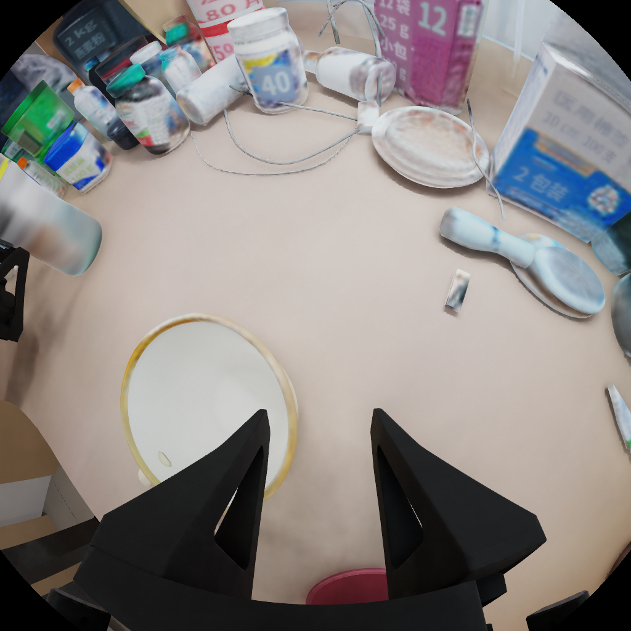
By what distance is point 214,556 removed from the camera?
0.042 m

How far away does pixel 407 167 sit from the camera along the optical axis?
172 mm

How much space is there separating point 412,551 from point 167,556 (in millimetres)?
77

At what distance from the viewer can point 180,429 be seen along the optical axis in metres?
0.137

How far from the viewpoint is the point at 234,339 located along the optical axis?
12.9 centimetres

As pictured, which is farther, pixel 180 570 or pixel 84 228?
pixel 84 228

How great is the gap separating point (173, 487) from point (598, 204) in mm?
283

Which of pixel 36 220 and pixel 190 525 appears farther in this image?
pixel 36 220

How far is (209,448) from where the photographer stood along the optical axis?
14.2 cm

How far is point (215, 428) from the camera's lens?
0.156 m

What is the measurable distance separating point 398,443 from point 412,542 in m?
0.041

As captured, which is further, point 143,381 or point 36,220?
point 36,220

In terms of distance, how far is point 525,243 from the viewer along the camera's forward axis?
14.4 cm

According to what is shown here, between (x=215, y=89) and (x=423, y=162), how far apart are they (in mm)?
224

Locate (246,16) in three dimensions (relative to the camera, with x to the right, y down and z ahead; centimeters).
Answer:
(-6.1, -26.4, 12.7)

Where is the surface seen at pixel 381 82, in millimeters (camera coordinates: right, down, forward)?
(60, -214, 179)

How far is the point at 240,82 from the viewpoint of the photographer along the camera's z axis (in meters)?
0.210
